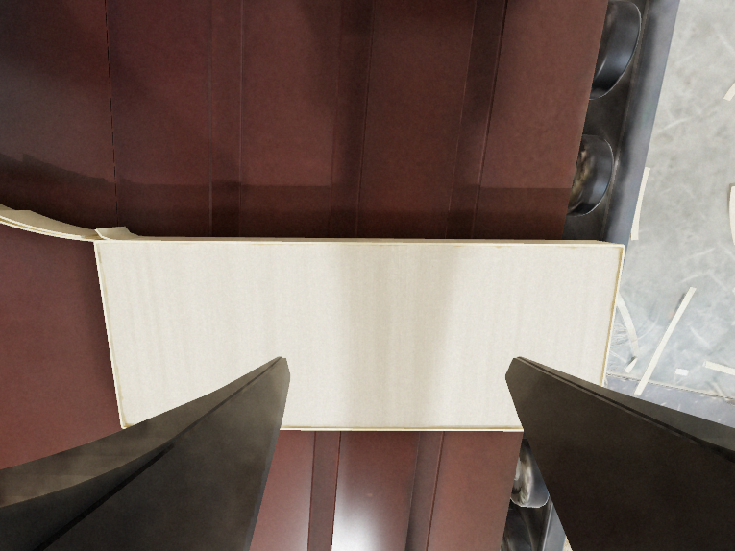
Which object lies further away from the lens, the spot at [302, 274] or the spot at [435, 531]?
The spot at [435, 531]
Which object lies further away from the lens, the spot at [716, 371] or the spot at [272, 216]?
The spot at [716, 371]
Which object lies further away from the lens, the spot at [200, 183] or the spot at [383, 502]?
The spot at [383, 502]
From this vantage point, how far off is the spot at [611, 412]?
6.9cm
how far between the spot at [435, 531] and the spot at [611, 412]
23.1cm
